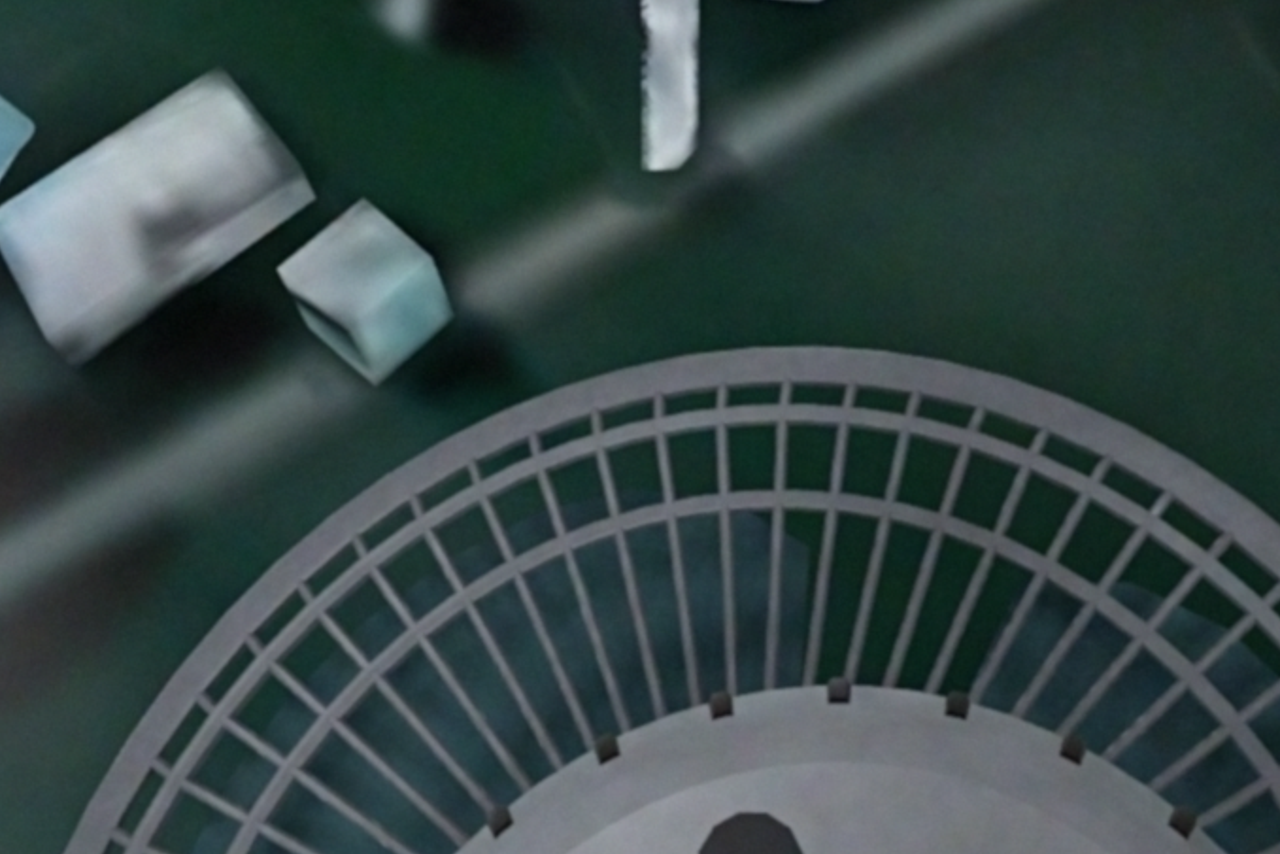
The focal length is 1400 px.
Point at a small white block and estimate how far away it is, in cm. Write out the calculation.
Position in the image: (165, 197)
Edges: (24, 297), (268, 124)
Size in the image = √((268 - 24)² + (297 - 124)²) = 299 px
Actual size ≈ 6.9 cm
Distance = focal length · actual size / size in the image = 1400 · 6.9 / 299 = 32.3 cm
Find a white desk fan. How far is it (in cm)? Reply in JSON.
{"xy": [476, 830], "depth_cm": 21.3}
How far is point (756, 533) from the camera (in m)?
0.237
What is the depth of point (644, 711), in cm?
22.1
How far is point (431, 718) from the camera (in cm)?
22.2
